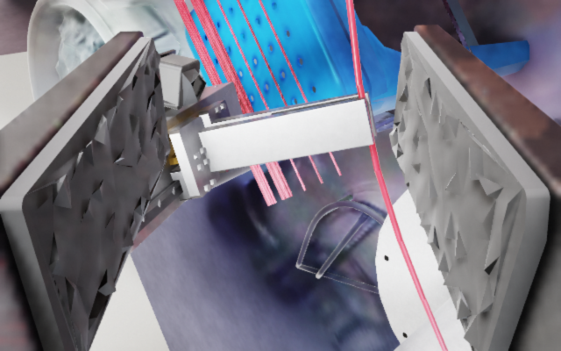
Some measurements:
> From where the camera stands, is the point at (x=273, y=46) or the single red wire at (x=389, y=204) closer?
The single red wire at (x=389, y=204) is closer to the camera.
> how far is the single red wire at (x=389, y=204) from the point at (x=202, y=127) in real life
Around 0.109 m.
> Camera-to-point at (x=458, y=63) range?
0.069 m from the camera.
